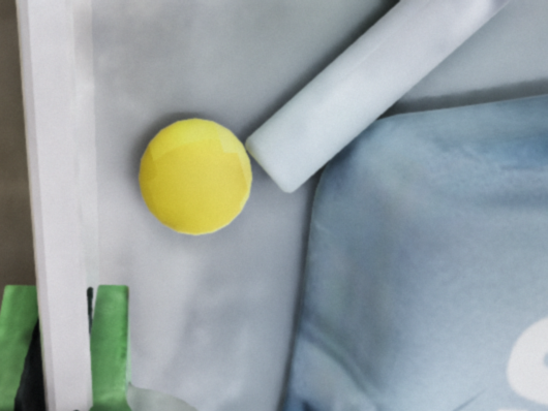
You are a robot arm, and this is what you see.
Could you tell me the width of the small yellow ovoid at (x=193, y=184) in inches?
0.9 in
What's the depth to the small yellow ovoid at (x=193, y=184)?
[A] 0.7 in [B] 3.3 in [C] 1.6 in [D] 7.2 in
[D]
